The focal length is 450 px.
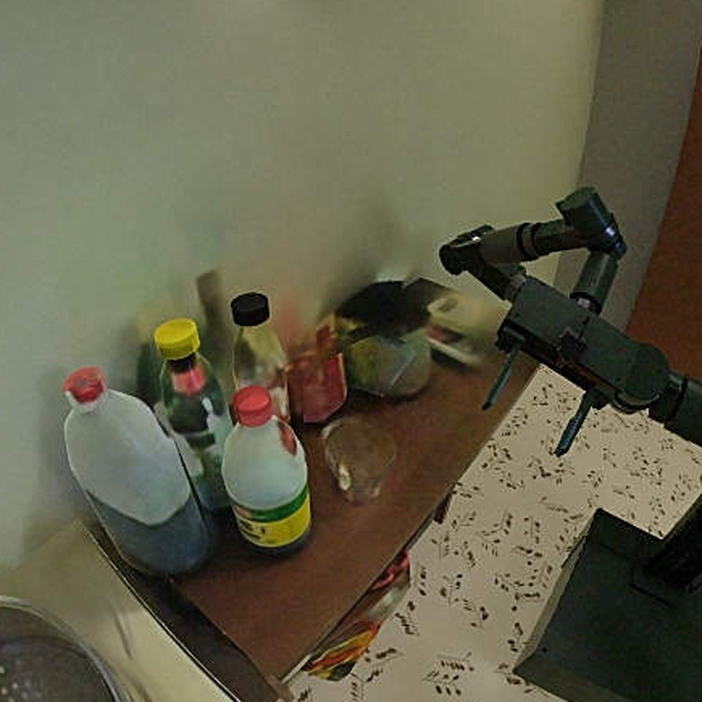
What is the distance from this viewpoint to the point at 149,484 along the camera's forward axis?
37.6 cm

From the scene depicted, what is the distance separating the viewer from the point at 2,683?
29.3cm

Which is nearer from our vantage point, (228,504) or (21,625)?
(21,625)

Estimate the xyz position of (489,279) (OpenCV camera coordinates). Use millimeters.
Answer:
(253, -134, 798)

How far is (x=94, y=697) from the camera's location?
0.31 meters

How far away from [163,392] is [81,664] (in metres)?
0.31

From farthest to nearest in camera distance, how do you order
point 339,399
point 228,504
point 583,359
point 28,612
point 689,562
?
point 689,562 → point 339,399 → point 228,504 → point 583,359 → point 28,612

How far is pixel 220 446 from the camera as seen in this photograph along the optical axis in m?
0.47

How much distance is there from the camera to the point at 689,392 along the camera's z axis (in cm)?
52.0

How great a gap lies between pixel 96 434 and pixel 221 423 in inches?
5.65

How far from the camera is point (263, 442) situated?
398 millimetres

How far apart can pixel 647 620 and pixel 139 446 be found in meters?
1.22

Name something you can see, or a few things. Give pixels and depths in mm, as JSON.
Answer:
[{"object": "white jug", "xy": [120, 438], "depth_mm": 359}, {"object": "glass", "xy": [346, 457], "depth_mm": 594}, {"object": "white bottle", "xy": [281, 522], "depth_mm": 438}, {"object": "red packet", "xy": [317, 396], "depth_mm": 636}]

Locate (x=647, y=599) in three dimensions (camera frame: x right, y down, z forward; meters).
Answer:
(0.788, 0.636, 0.880)

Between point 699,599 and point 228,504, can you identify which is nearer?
point 228,504

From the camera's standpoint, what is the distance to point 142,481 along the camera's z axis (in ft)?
1.22

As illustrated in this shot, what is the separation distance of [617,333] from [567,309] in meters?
0.07

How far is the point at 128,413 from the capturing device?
1.220ft
